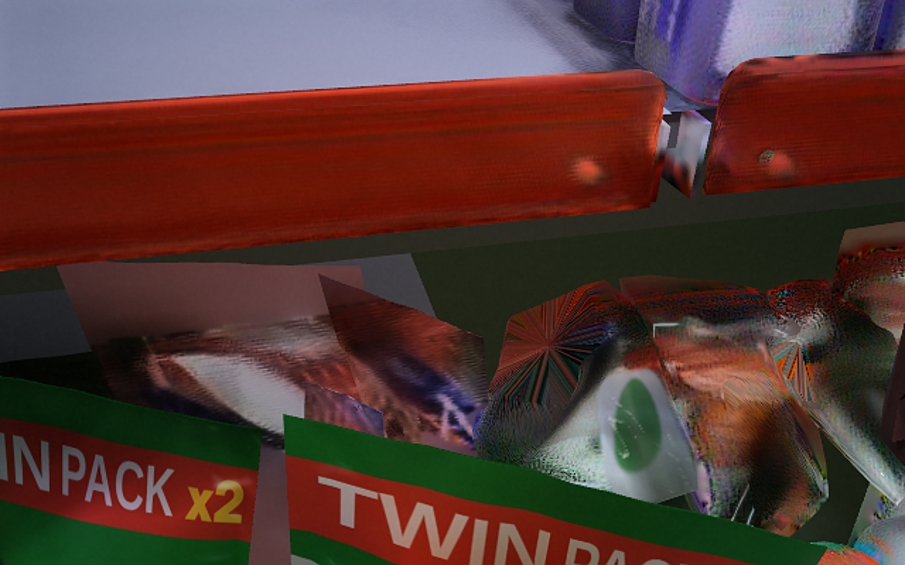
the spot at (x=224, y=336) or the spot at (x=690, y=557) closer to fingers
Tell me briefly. Go with the spot at (x=690, y=557).
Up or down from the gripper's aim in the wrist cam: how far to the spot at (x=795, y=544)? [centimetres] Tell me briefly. 20.6 cm down in the tool frame.
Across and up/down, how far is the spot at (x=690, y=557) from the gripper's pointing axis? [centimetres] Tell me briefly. Go 10.5 cm to the right and 20.7 cm down.
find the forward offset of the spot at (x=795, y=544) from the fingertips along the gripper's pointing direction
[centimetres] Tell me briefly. 21.7 cm or so.
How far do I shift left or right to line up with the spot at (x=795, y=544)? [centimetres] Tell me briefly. From here, 14.9 cm to the right.
